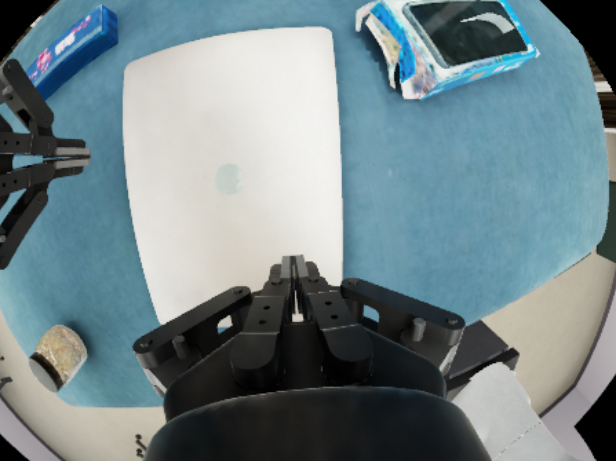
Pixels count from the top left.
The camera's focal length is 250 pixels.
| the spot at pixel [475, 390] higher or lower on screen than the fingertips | lower |
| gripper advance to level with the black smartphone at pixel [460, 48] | 43 millimeters |
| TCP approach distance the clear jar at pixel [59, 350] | 30 millimeters |
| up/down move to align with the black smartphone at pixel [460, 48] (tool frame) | 198 millimeters up |
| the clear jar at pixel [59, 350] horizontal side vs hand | left |
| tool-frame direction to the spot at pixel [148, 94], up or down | up |
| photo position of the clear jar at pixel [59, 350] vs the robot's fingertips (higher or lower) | lower |
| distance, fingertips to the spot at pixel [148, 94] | 223 millimeters |
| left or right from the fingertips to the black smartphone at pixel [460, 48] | right |
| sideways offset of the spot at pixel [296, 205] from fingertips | 5 millimeters right |
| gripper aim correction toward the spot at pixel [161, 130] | 121 millimeters left / 112 millimeters up |
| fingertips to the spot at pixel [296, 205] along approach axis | 77 millimeters |
